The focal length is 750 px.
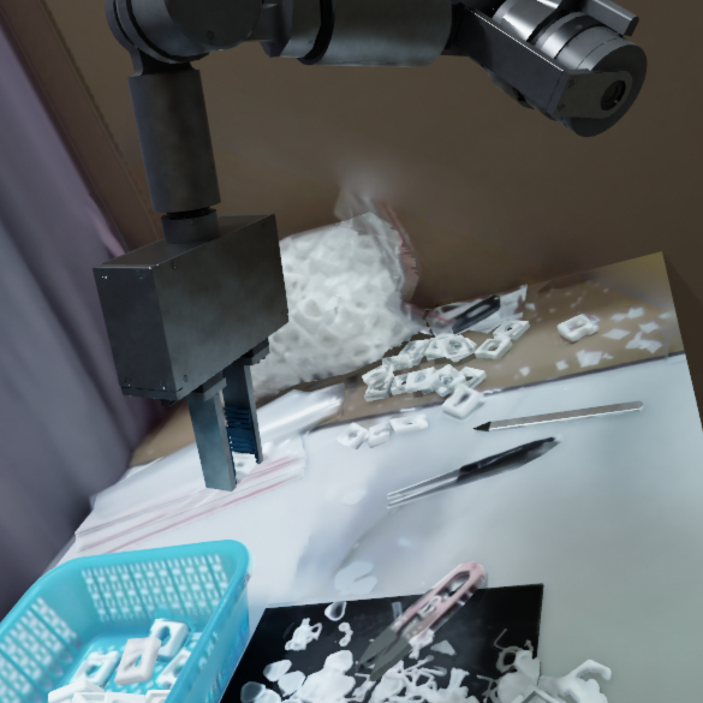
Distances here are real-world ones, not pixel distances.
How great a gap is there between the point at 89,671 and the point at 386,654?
0.255 metres

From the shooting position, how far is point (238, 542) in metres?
0.539

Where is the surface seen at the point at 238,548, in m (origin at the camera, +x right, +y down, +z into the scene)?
(-0.080, 0.140, 0.533)

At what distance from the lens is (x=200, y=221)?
1.542 ft

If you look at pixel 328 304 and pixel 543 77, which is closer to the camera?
pixel 543 77

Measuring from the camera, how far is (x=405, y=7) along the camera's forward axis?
462mm

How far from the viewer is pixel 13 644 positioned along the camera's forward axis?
1.859 ft

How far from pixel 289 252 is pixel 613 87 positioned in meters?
0.426

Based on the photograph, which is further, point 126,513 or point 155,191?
point 126,513

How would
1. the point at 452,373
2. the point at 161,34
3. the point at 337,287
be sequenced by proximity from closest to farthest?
the point at 161,34 < the point at 452,373 < the point at 337,287

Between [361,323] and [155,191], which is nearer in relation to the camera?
[155,191]

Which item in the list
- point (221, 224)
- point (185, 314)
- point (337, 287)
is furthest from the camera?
point (337, 287)

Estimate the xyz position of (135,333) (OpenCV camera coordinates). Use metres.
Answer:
(-0.128, -0.011, 0.443)

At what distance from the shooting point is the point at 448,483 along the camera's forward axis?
61.2cm

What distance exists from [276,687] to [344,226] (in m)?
0.498

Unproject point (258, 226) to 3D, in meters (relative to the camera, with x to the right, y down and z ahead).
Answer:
(-0.064, -0.087, 0.521)

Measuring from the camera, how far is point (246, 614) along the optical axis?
53.4 centimetres

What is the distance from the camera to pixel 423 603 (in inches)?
19.62

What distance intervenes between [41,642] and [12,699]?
4.5cm

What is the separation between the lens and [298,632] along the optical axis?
1.729ft

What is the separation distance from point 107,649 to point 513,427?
1.247 ft

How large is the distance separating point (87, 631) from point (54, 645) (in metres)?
0.029

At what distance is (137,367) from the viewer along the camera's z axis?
17.79 inches
